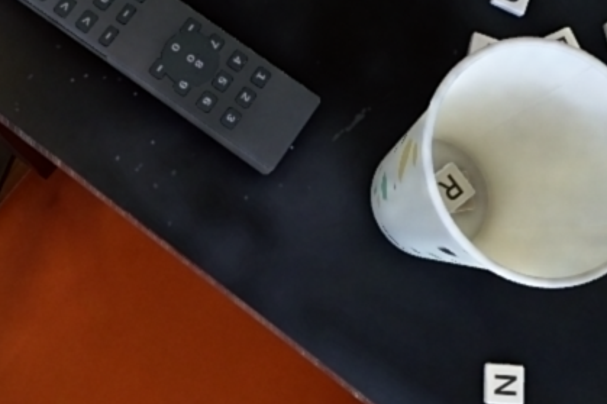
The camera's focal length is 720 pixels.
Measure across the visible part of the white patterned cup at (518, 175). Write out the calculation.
Real span ≈ 8.8 cm
Opposite edges: (493, 272), (554, 40)
Apparent span = sqrt((554 - 493)^2 + (272 - 40)^2) = 240 px
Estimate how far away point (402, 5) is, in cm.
37.5
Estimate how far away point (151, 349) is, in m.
0.741
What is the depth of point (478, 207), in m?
0.354
